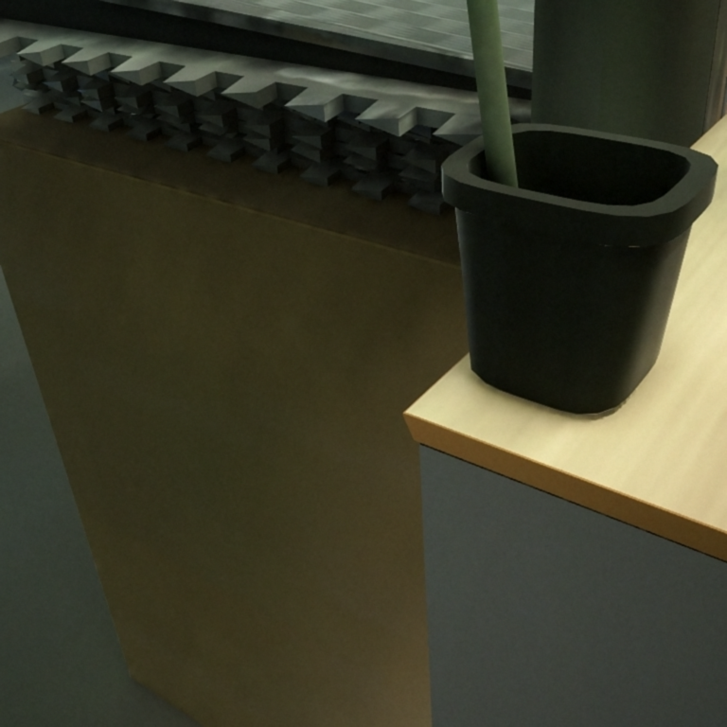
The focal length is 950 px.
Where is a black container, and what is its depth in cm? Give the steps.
Location: (574, 303)
Edges: (538, 404), (587, 129)
Size in pixels = √((587 − 538)² + (404 − 129)²) = 279 px
Real size ≈ 6.9 cm
Distance from the camera = focal length × real size / size in pixels = 950 × 6.9 / 279 = 23.5 cm
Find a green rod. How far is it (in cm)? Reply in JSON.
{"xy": [492, 62], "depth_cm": 21.8}
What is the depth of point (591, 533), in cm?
22.6
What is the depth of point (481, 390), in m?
0.245
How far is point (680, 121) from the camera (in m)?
0.437
